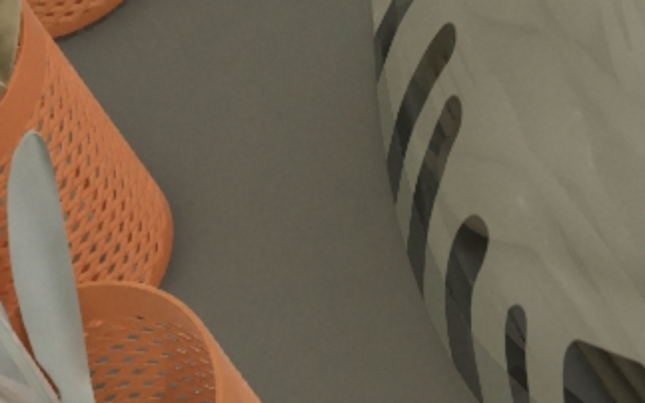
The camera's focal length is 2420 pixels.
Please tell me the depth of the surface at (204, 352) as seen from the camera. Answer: Around 0.643 m
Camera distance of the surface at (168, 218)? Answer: Around 0.781 m
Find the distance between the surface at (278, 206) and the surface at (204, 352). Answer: Around 0.135 m
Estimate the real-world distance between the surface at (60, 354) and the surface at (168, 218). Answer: Around 0.142 m
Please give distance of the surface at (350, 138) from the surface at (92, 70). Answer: Around 0.115 m
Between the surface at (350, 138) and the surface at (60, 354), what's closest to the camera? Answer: The surface at (60, 354)
